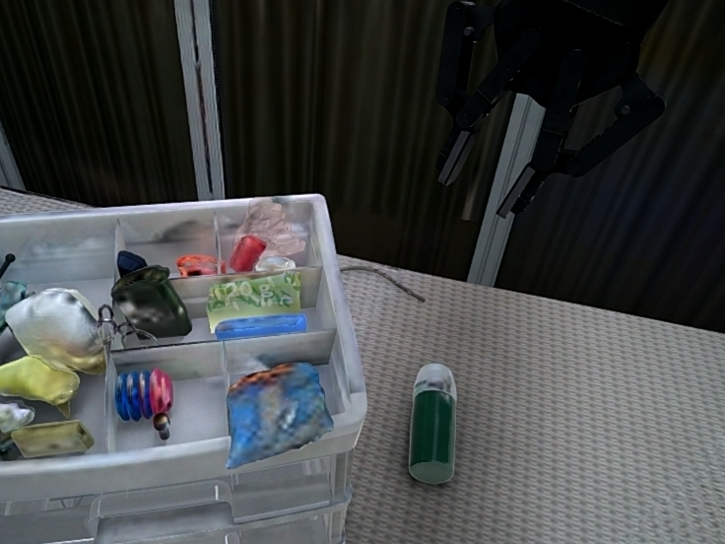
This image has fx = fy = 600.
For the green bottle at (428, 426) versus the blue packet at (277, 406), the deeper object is the green bottle.
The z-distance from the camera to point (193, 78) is 75.0 cm.
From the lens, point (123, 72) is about 81.4 cm away.
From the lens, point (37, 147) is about 104.0 cm away.
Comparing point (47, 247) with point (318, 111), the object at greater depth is point (318, 111).
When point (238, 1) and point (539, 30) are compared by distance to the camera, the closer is point (539, 30).
